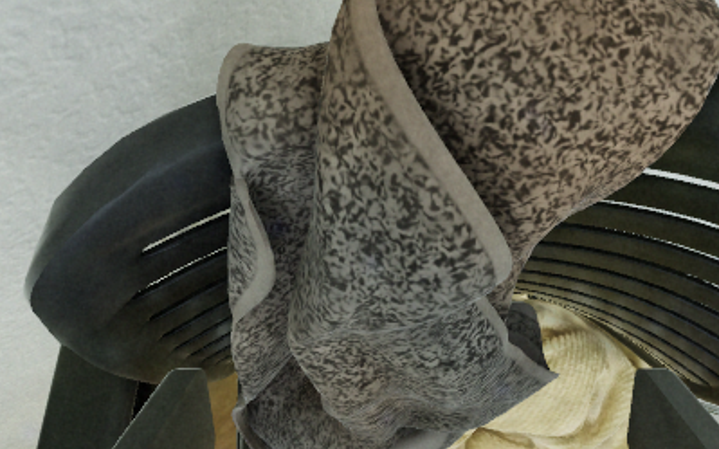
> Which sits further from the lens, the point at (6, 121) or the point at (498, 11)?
The point at (6, 121)
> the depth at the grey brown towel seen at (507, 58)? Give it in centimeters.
Approximately 14.0 centimeters
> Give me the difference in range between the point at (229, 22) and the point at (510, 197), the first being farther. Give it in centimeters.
Approximately 17.5 centimeters
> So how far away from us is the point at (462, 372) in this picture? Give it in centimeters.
Approximately 21.0 centimeters
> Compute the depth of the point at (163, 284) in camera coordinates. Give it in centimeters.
Approximately 23.2 centimeters
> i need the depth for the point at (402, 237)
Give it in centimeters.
Approximately 14.5 centimeters
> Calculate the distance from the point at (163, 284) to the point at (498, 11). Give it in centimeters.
Approximately 18.7 centimeters
